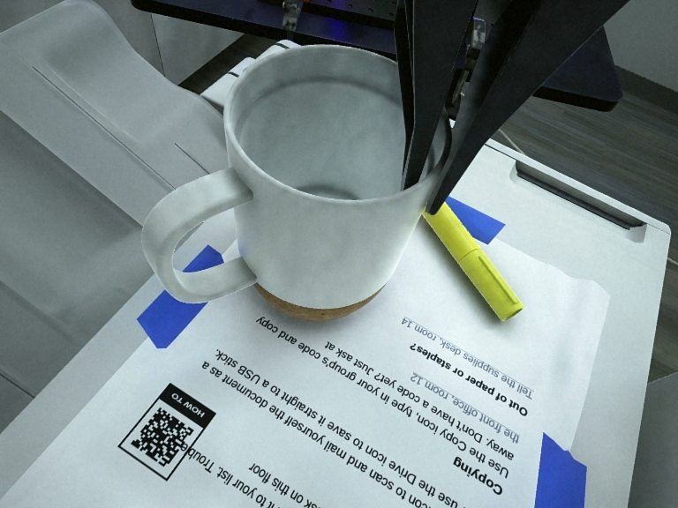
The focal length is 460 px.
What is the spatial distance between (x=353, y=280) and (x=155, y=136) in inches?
10.33

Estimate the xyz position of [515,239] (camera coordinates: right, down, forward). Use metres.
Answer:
(0.119, -0.010, 0.308)

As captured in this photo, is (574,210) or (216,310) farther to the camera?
(574,210)

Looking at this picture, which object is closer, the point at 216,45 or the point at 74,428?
the point at 74,428

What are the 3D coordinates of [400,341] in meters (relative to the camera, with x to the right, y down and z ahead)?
(0.034, 0.049, 0.257)

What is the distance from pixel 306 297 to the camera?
0.211 metres

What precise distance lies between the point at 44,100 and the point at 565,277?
391mm

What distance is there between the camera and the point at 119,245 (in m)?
0.349

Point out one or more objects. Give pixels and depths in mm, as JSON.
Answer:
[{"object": "white mug", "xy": [286, 118], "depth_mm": 218}]

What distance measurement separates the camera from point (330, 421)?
22.9cm

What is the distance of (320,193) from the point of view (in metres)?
0.268

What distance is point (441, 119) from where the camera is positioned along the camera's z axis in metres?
0.184

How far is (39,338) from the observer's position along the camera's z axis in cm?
29.8

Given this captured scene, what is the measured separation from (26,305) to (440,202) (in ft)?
0.912

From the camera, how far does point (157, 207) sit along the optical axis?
160mm

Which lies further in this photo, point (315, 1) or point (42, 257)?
point (315, 1)

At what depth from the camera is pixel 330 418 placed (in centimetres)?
22.9

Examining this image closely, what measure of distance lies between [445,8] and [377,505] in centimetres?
20.3
